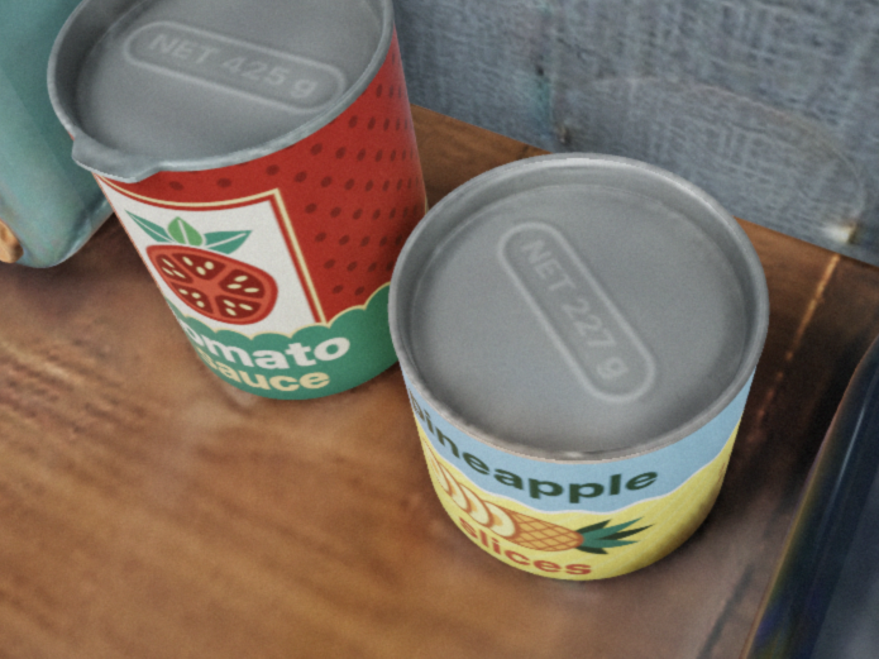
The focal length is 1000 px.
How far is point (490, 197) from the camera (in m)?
0.197
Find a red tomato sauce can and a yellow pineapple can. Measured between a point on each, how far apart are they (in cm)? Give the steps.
Red tomato sauce can: at (243, 249), depth ~ 18.7 cm
Yellow pineapple can: at (605, 521), depth ~ 17.8 cm
Gap in the image plane ~ 8.2 cm
Depth gap = 18.7 - 17.8 = 0.9 cm
Distance = sqrt(gap in the image plane**2 + depth gap**2) = sqrt(8.2**2 + 0.9**2) = 8.2 cm
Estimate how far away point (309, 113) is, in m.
0.182
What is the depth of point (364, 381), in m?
0.235
